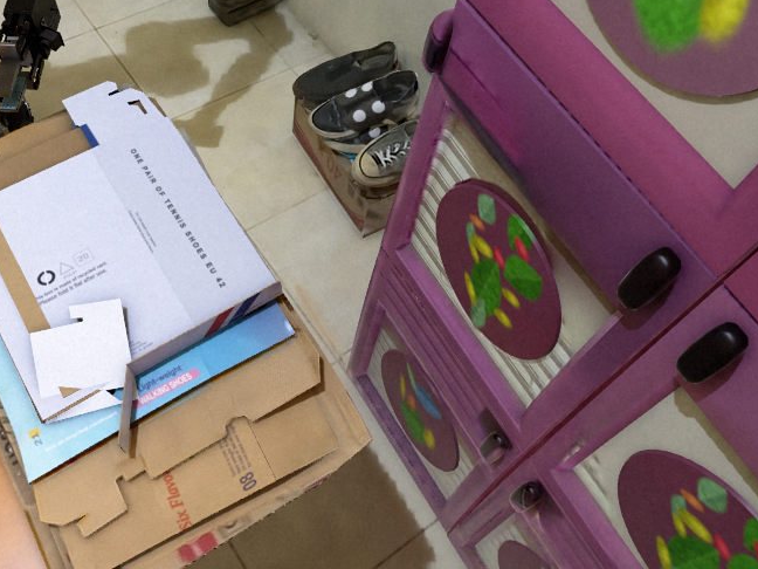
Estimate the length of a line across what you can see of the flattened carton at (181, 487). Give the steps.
True size ≈ 31.8 cm
Edges: (66, 549), (323, 413)
Apparent size = √((323 - 66)² + (549 - 413)²) = 291 px
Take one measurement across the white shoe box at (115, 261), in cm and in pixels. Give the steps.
True size ≈ 31.6 cm
Edges: (2, 338), (218, 192)
Apparent size = √((218 - 2)² + (338 - 192)²) = 261 px
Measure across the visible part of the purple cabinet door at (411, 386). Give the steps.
True size ≈ 39.6 cm
Edges: (360, 316), (488, 491)
Apparent size = √((488 - 360)² + (491 - 316)²) = 217 px
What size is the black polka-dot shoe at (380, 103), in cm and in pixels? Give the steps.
True size ≈ 26.4 cm
Edges: (314, 131), (419, 88)
Apparent size = √((419 - 314)² + (131 - 88)²) = 113 px
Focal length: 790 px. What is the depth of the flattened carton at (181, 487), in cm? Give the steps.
Depth = focal length · true size / apparent size = 790 · 31.8 / 291 = 86.3 cm
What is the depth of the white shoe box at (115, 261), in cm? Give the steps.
Depth = focal length · true size / apparent size = 790 · 31.6 / 261 = 95.6 cm
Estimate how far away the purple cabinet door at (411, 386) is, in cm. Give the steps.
Depth = focal length · true size / apparent size = 790 · 39.6 / 217 = 144.2 cm
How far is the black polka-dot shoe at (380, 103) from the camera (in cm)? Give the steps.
Depth = focal length · true size / apparent size = 790 · 26.4 / 113 = 184.6 cm
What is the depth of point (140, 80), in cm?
216.5
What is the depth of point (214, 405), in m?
0.93
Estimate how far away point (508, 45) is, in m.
0.82
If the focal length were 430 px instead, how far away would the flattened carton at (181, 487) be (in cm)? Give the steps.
Depth = focal length · true size / apparent size = 430 · 31.8 / 291 = 47.0 cm
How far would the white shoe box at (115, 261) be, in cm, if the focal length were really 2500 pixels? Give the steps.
Depth = focal length · true size / apparent size = 2500 · 31.6 / 261 = 302.7 cm
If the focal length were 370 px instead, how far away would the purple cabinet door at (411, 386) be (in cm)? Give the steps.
Depth = focal length · true size / apparent size = 370 · 39.6 / 217 = 67.5 cm
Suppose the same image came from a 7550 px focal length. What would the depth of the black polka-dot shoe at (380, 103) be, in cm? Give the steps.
Depth = focal length · true size / apparent size = 7550 · 26.4 / 113 = 1763.9 cm
